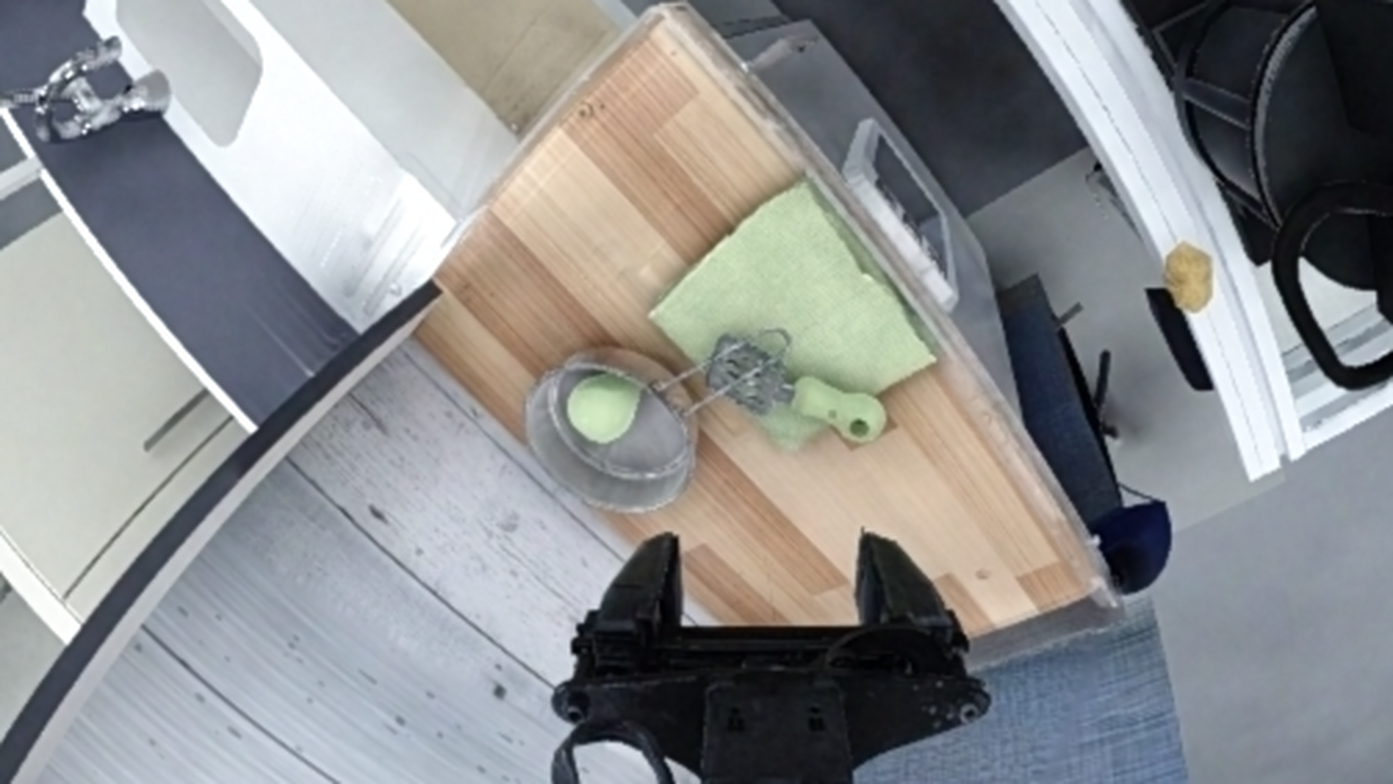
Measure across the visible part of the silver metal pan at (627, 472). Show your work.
Physical span: about 7.7 cm
Edge pixels: (655, 363), (671, 501)
Span in pixels = sqrt((671 - 655)^2 + (501 - 363)^2) = 139 px
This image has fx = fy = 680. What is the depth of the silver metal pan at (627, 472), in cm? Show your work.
Depth = focal length * physical span / span in pixels = 680 * 7.7 / 139 = 37.7 cm
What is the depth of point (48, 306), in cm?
52.6
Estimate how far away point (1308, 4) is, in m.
0.113
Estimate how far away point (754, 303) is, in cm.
31.0
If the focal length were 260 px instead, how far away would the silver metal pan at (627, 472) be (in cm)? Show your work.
Depth = focal length * physical span / span in pixels = 260 * 7.7 / 139 = 14.4 cm
